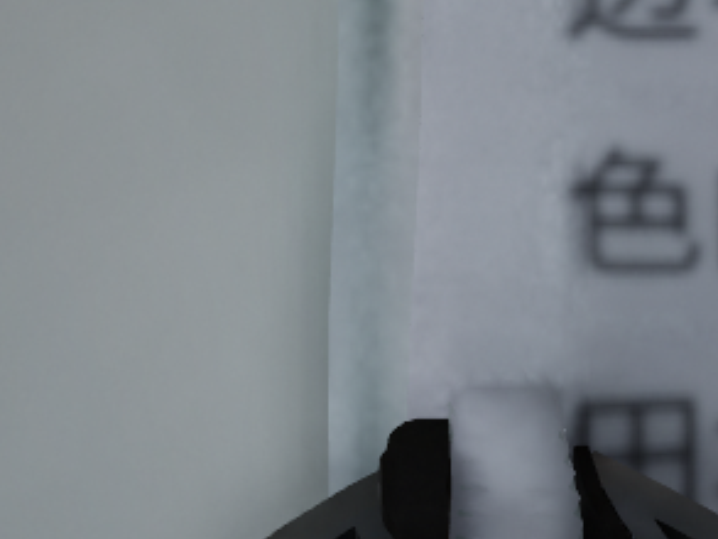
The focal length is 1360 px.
Q1. Tell me which of pixel [427, 537] and pixel [479, 270] is more distant from the lens.
A1. Probably pixel [479, 270].

Q2. Compute the norm of the vector from pixel [427, 537] to pixel [383, 385]. No need to be exact.
A2. About 3 cm apart.

Q3. Depth to pixel [638, 231], please. No need to be exact.
A3. The depth is 11 cm.

Q4. What's the camera depth reading for pixel [412, 231]? No need to be exact.
A4. Looks like 11 cm.

Q5. What's the camera depth reading for pixel [383, 385]? No need to be exact.
A5. Looks like 11 cm.

Q6. How far do you reckon pixel [412, 231] is from pixel [638, 231]? No need to be exact.
A6. Estimated: 2 cm.

